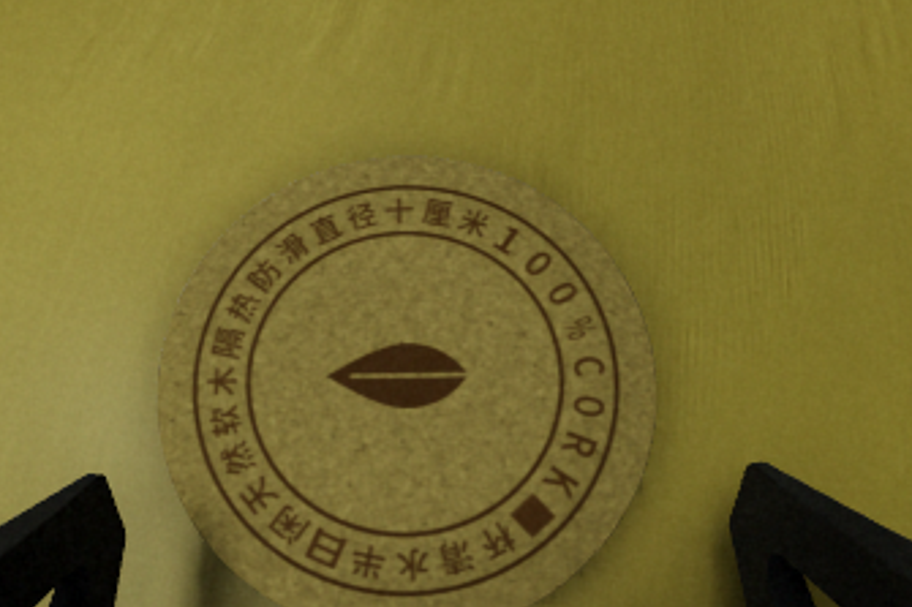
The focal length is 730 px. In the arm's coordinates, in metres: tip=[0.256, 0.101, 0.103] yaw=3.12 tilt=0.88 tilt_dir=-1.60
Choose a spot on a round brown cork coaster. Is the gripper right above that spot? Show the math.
Round brown cork coaster: at (461, 347)
Going straight down, the gripper lands at: (427, 523)
Gap right in the image ~ 0.007 m
Gap up in the image ~ 0.033 m
Image right, in the arm's axes = (cos(yaw), sin(yaw)) = (cos(3.12), sin(3.12)) = (-1.000, 0.022)
Image up, in the arm's axes = (-sin(yaw), cos(yaw)) = (-0.022, -1.000)
Move = gap right * image right + gap up * image up = 0.007 * (-1.000, 0.022) + 0.033 * (-0.022, -1.000) = (-0.008, -0.033) m
New position = tip + move = (0.256, 0.101) + (-0.008, -0.033) = (0.248, 0.068) m
Length of the move = sqrt((-0.008)**2 + (-0.033)**2) = 0.034 m
Lined up (within 0.02 m)? 0.034 >= 0.02, so no
